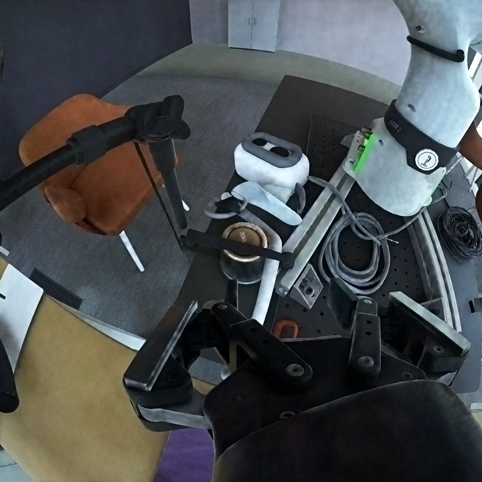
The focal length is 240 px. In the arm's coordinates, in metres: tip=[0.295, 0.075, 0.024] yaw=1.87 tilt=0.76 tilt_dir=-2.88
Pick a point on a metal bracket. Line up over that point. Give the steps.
Metal bracket: pixel (310, 287)
Spot straight below the gripper: (265, 317)
Offset right in the picture ≈ 0.066 m
Offset up in the picture ≈ 0.045 m
Picture right, in the arm's axes = (cos(yaw), sin(yaw)) = (cos(1.87), sin(1.87)) = (-0.295, 0.956)
Picture up, in the arm's axes = (-sin(yaw), cos(yaw)) = (-0.956, -0.295)
Move = offset right × picture right + offset up × picture up = 0.066 × (-0.295, 0.956) + 0.045 × (-0.956, -0.295) = (-0.062, 0.050) m
New position = tip + move = (0.295, 0.075) + (-0.062, 0.050) = (0.233, 0.125) m
Distance to move = √((-0.062)² + 0.050²) = 0.080 m
Lined up before moving (within 0.02 m)? 0.080 ≥ 0.02, so no
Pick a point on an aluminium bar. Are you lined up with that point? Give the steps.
Aluminium bar: pixel (439, 286)
Spot straight below the gripper: (265, 317)
Offset right in the picture ≈ 0.290 m
Offset up in the picture ≈ 0.024 m
Picture right, in the arm's axes = (cos(yaw), sin(yaw)) = (cos(1.87), sin(1.87)) = (-0.295, 0.956)
Picture up, in the arm's axes = (-sin(yaw), cos(yaw)) = (-0.956, -0.295)
Move = offset right × picture right + offset up × picture up = 0.290 × (-0.295, 0.956) + 0.024 × (-0.956, -0.295) = (-0.108, 0.270) m
New position = tip + move = (0.295, 0.075) + (-0.108, 0.270) = (0.187, 0.345) m
Distance to move = √((-0.108)² + 0.270²) = 0.291 m
Lined up (within 0.02 m)? 0.291 ≥ 0.02, so no
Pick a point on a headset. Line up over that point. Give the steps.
Headset: pixel (266, 160)
Spot straight below the gripper: (265, 317)
Offset right in the picture ≈ 0.010 m
Offset up in the picture ≈ 0.239 m
Picture right, in the arm's axes = (cos(yaw), sin(yaw)) = (cos(1.87), sin(1.87)) = (-0.295, 0.956)
Picture up, in the arm's axes = (-sin(yaw), cos(yaw)) = (-0.956, -0.295)
Move = offset right × picture right + offset up × picture up = 0.010 × (-0.295, 0.956) + 0.239 × (-0.956, -0.295) = (-0.231, -0.061) m
New position = tip + move = (0.295, 0.075) + (-0.231, -0.061) = (0.064, 0.014) m
Distance to move = √((-0.231)² + (-0.061)²) = 0.239 m
Lined up before moving (within 0.02 m)? 0.239 ≥ 0.02, so no
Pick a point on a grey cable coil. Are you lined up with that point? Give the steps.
Grey cable coil: pixel (364, 218)
Spot straight below the gripper: (265, 317)
Offset right in the picture ≈ 0.179 m
Offset up in the picture ≈ 0.160 m
Picture right, in the arm's axes = (cos(yaw), sin(yaw)) = (cos(1.87), sin(1.87)) = (-0.295, 0.956)
Picture up, in the arm's axes = (-sin(yaw), cos(yaw)) = (-0.956, -0.295)
Move = offset right × picture right + offset up × picture up = 0.179 × (-0.295, 0.956) + 0.160 × (-0.956, -0.295) = (-0.206, 0.124) m
New position = tip + move = (0.295, 0.075) + (-0.206, 0.124) = (0.089, 0.199) m
Distance to move = √((-0.206)² + 0.124²) = 0.240 m
Lined up (within 0.02 m)? 0.240 ≥ 0.02, so no
